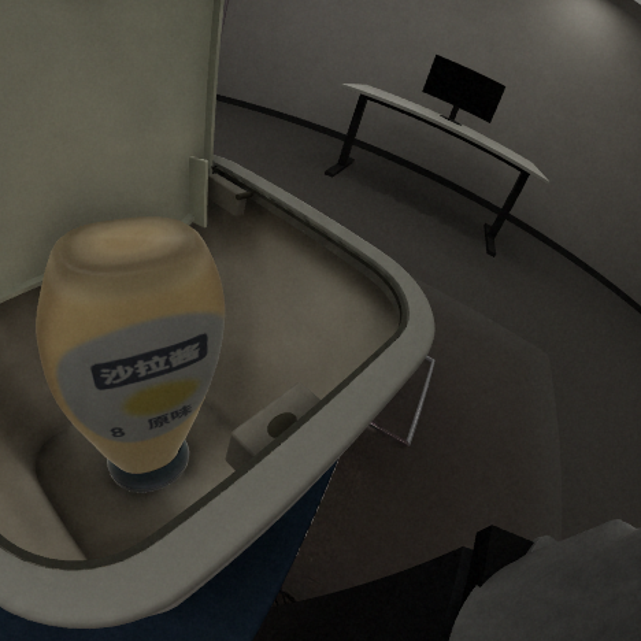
Operator: From the camera, how far is the cream sauce bottle seen at (139, 332)?
Robot: 10.5 centimeters
Operator: For this image, determine the depth of point (159, 559).
Robot: 4.3 centimeters
Operator: Nearer to camera: point (223, 266), or point (291, 443)?
Robot: point (291, 443)
Operator: how much farther is point (464, 585) compared to point (185, 195)
Robot: 5.6 centimeters
Operator: Distance from point (162, 291) to the cream sauce bottle seen at (139, 332)?
Robot: 1.5 centimeters
Operator: Which sits closer to the camera, point (162, 291) or point (302, 622), in this frame?
Robot: point (162, 291)
